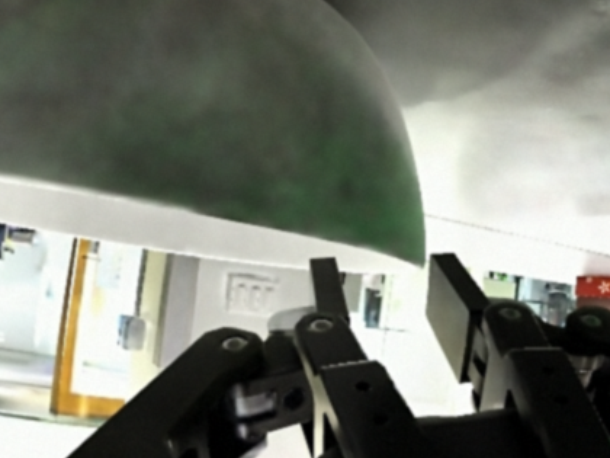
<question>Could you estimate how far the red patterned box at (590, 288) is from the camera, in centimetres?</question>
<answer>Approx. 86.2 cm</answer>
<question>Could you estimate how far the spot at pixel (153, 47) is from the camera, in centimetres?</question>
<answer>Approx. 8.7 cm</answer>
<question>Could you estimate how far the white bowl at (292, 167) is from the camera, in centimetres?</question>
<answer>Approx. 9.4 cm</answer>
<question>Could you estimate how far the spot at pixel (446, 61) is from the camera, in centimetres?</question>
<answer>Approx. 18.0 cm</answer>
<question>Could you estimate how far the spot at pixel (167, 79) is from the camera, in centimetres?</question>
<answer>Approx. 8.6 cm</answer>
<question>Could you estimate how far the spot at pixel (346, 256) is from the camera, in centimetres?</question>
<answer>Approx. 20.7 cm</answer>
